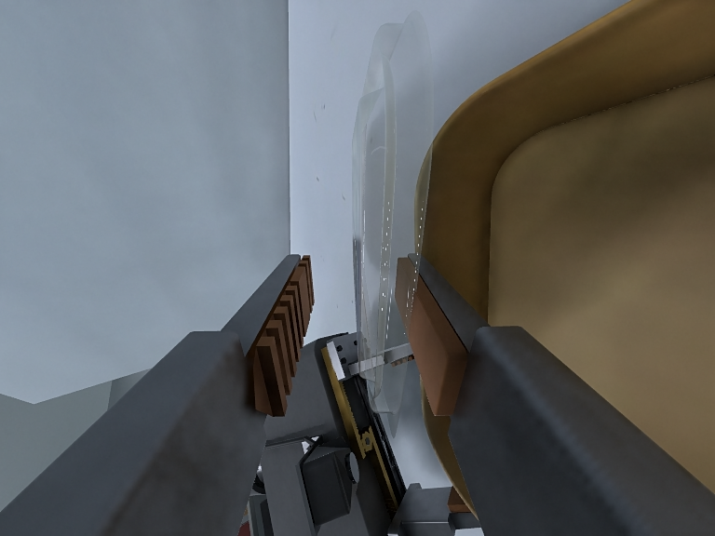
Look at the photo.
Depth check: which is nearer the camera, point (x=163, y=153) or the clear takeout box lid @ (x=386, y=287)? The clear takeout box lid @ (x=386, y=287)
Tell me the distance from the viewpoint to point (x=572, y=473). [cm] 1.7 centimetres
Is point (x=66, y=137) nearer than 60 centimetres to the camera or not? Yes
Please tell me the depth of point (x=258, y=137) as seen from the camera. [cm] 34.8 centimetres
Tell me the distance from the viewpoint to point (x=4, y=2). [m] 0.194 metres
